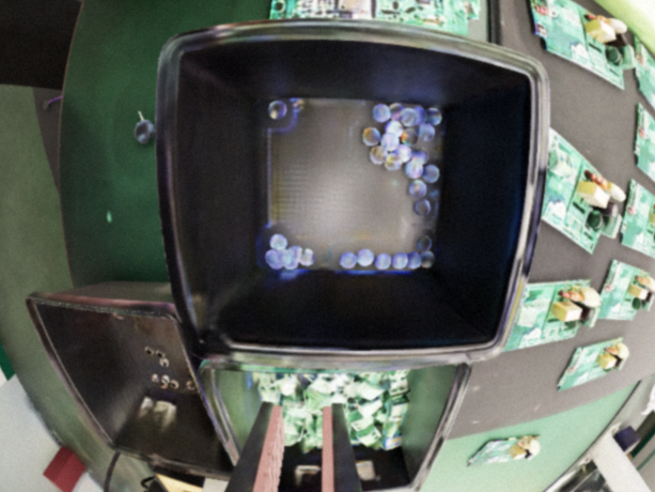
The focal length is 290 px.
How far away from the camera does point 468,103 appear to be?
94 millimetres

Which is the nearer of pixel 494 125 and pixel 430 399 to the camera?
pixel 494 125

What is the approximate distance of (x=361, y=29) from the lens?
2.33 inches

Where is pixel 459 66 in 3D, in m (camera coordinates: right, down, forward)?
(0.040, -0.053, 0.068)

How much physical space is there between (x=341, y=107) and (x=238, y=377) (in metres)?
0.126

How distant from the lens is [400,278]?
12.8cm

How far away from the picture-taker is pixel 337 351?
0.291ft

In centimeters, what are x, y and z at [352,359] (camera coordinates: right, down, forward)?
(0.8, 3.8, 8.9)

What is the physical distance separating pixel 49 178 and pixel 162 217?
1.350 m

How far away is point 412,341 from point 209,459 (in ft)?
0.441

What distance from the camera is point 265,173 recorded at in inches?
4.70

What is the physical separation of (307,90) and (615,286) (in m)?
0.244

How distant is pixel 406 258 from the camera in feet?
0.418

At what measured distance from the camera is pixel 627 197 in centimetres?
11.6

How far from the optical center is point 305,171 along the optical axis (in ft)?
0.391

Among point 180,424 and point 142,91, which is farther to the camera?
point 180,424

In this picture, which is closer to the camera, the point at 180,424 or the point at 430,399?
the point at 430,399
